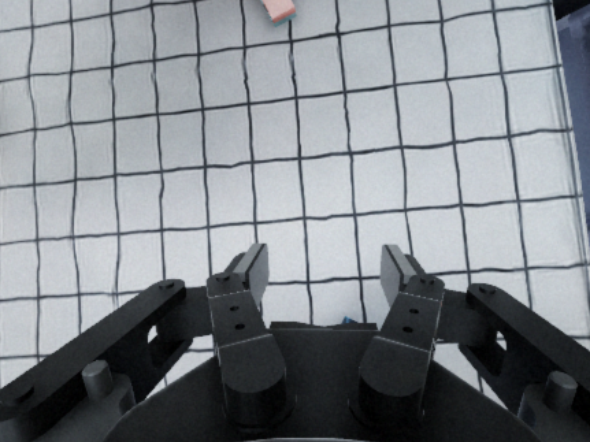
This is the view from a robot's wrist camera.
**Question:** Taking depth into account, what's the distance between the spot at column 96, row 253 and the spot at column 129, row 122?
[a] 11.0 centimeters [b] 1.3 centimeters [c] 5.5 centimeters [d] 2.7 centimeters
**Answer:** [a]

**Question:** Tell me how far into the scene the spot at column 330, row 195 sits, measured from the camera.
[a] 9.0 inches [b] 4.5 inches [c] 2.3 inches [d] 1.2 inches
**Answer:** [a]

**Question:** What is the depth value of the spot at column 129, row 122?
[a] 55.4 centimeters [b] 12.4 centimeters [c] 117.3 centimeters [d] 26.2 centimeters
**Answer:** [d]

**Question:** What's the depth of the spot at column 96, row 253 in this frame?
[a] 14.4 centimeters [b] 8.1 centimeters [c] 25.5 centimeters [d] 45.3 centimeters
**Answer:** [c]

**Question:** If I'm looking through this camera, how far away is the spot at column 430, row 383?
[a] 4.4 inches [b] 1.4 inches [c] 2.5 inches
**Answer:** [c]

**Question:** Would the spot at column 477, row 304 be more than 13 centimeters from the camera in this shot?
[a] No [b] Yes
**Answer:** [a]

